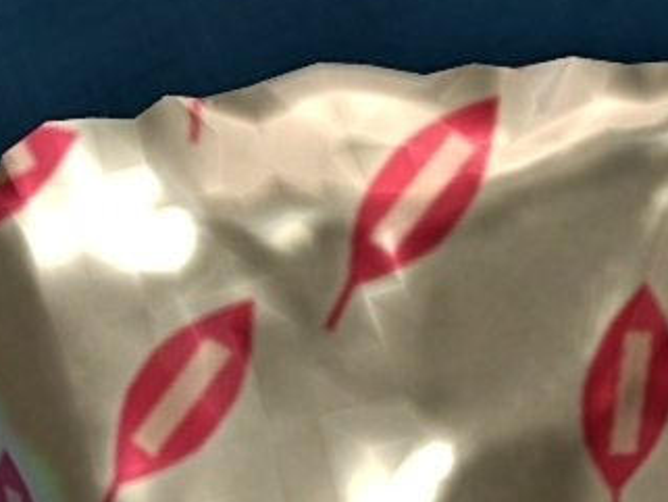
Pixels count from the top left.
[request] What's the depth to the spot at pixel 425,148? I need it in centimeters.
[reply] 12.2
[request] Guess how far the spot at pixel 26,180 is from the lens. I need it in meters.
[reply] 0.120
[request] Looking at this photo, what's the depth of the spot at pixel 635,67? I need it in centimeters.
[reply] 12.5
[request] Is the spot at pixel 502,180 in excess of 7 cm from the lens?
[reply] yes
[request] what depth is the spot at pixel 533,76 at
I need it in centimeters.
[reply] 12.7
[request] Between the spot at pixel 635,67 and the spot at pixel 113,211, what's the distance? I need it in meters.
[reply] 0.046
